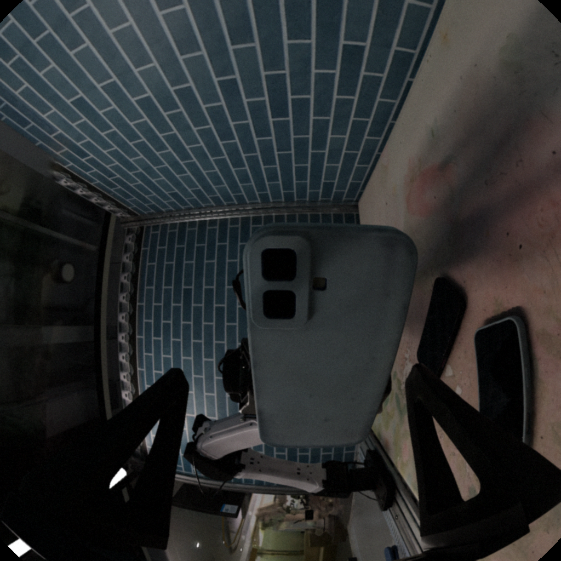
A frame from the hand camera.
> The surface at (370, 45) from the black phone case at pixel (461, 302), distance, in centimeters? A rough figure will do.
38 cm
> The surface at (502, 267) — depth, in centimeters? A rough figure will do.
19 cm
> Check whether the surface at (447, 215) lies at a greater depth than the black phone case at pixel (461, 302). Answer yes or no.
yes
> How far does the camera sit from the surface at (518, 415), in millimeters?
137 mm
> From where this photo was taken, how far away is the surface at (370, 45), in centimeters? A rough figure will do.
26 cm
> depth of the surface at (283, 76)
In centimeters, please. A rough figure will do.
34 cm
